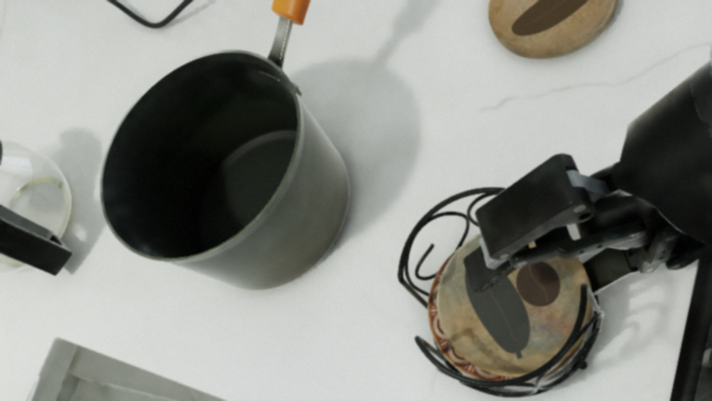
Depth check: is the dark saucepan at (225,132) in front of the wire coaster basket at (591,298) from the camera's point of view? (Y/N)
N
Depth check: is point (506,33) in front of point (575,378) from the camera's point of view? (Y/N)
N
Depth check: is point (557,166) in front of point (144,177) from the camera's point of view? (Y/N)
Y
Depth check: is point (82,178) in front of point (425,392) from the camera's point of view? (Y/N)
N
